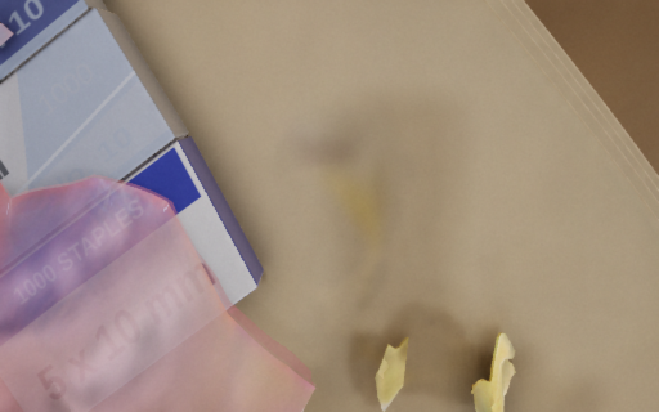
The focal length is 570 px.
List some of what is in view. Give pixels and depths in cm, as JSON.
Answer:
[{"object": "yellow crumpled scrap", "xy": [485, 402], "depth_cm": 14.1}]

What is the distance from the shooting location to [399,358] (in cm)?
14.9

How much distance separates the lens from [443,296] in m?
0.150

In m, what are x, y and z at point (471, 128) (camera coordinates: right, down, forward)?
(0.035, -0.019, 0.141)

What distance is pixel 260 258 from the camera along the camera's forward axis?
14.8cm

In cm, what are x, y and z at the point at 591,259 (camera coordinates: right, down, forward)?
(6.8, 1.4, 14.8)

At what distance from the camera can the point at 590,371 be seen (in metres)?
0.154

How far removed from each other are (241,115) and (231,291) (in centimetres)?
4.3

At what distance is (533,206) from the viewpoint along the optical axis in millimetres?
145

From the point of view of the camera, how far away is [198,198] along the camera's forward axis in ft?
0.431

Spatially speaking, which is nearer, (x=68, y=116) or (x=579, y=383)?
(x=68, y=116)

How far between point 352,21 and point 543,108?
0.052 meters

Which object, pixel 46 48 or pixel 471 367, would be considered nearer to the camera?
pixel 46 48

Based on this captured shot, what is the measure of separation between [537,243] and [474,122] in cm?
3.6

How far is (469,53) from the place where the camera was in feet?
0.451

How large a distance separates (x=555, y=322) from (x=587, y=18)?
82.1cm

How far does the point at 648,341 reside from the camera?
0.152 meters
